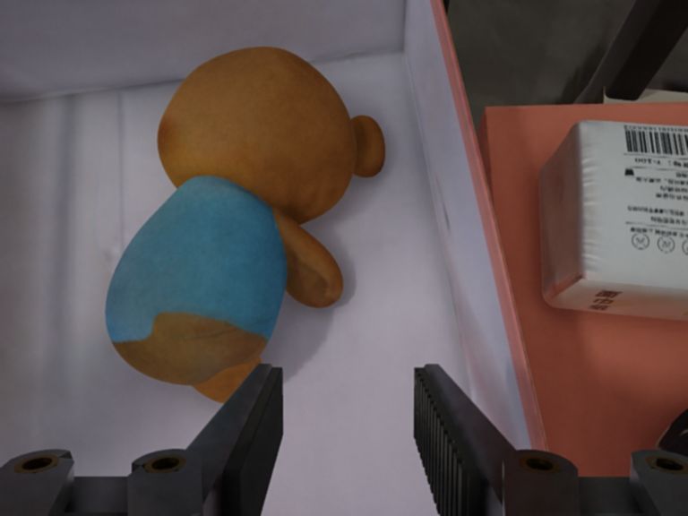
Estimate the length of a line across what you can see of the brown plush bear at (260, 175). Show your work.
Physical span ≈ 17.9 cm
Opposite edges: (192, 386), (299, 57)
Apparent span = √((299 - 192)² + (386 - 57)²) = 346 px
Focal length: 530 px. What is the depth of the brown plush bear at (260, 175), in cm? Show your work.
Depth = focal length · physical span / apparent span = 530 · 17.9 / 346 = 27.4 cm
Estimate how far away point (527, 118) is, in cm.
31.1
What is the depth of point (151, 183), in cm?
34.4
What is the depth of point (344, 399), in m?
0.295
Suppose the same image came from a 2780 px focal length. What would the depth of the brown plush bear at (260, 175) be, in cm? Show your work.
Depth = focal length · physical span / apparent span = 2780 · 17.9 / 346 = 143.8 cm
